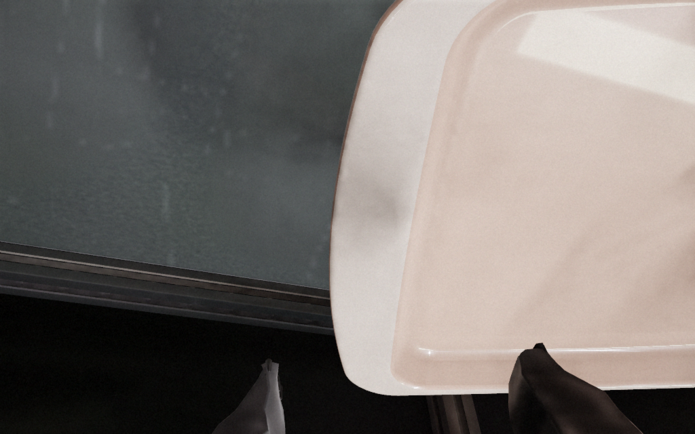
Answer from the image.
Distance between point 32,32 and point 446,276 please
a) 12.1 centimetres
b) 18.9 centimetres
b)
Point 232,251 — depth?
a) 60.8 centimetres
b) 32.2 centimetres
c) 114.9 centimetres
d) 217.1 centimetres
b)
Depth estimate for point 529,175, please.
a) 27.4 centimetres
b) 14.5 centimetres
b)
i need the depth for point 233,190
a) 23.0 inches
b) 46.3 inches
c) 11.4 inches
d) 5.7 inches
c)
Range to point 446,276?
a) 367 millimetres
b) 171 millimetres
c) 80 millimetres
b)
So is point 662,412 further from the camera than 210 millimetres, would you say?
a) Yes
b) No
a)
